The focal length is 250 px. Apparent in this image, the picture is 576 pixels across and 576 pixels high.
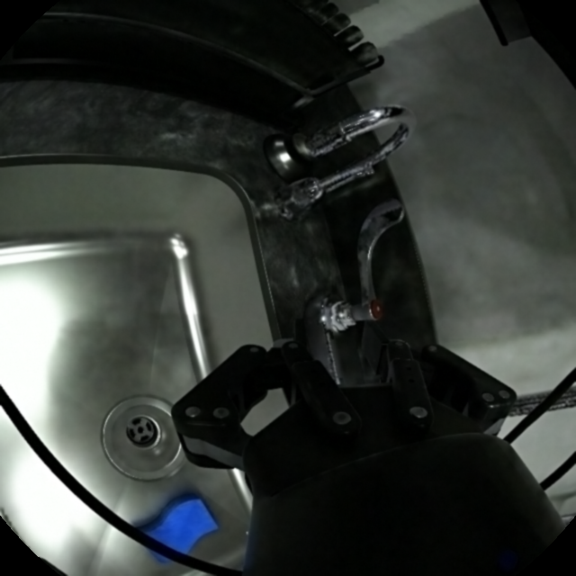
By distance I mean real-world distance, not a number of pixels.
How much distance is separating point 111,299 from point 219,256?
0.463ft

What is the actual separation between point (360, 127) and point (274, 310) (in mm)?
162

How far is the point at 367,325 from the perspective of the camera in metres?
0.158

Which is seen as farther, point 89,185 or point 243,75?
point 243,75

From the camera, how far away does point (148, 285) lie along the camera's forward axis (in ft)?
0.923

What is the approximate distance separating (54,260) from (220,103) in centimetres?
26.0

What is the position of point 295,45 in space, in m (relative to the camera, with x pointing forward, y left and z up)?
(0.174, -0.008, 0.249)

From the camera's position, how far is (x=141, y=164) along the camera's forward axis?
166 millimetres

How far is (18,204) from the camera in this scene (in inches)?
5.01

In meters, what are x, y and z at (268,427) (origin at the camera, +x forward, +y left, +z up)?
(0.073, 0.006, -0.045)

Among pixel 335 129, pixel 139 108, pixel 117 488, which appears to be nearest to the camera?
pixel 335 129

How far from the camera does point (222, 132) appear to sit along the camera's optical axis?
8.86 inches

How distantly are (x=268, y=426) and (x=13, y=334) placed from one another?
0.296 metres

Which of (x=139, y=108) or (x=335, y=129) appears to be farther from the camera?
(x=139, y=108)

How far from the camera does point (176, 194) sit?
0.778 feet

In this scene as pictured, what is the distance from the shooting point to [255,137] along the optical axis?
258 millimetres

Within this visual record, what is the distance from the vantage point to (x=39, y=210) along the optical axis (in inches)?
5.98
